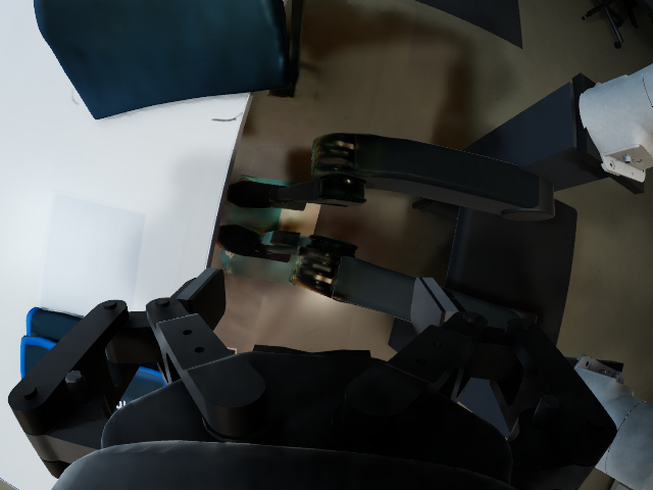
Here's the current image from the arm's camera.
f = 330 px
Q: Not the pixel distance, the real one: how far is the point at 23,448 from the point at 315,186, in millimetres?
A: 757
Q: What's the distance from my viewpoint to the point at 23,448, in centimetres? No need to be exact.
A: 30
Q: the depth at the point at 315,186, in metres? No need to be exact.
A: 0.68
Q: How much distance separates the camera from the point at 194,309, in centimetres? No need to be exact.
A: 11
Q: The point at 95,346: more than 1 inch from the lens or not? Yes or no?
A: Yes.
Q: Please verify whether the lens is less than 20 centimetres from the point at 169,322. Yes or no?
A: Yes.
